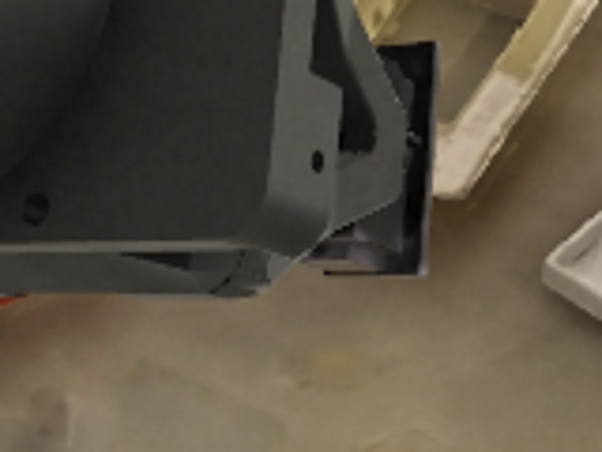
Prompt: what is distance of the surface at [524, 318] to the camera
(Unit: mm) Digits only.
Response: 435

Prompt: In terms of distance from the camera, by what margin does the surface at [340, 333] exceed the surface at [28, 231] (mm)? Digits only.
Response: 243

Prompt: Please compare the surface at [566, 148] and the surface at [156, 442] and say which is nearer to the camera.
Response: surface at [156, 442]

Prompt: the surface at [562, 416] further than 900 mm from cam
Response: no

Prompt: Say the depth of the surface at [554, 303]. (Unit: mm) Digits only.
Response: 439

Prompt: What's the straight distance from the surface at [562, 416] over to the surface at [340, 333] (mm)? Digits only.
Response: 58

